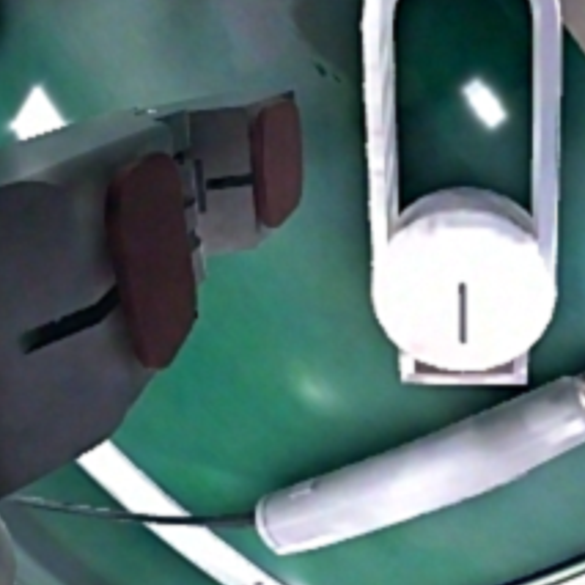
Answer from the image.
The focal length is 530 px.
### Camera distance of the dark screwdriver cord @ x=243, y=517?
About 28.1 centimeters.

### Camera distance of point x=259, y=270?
About 21.5 centimeters.

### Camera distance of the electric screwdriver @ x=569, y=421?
About 17.2 centimeters.

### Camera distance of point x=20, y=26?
About 20.7 centimeters.

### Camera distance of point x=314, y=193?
About 19.2 centimeters.

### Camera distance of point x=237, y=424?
About 26.1 centimeters.

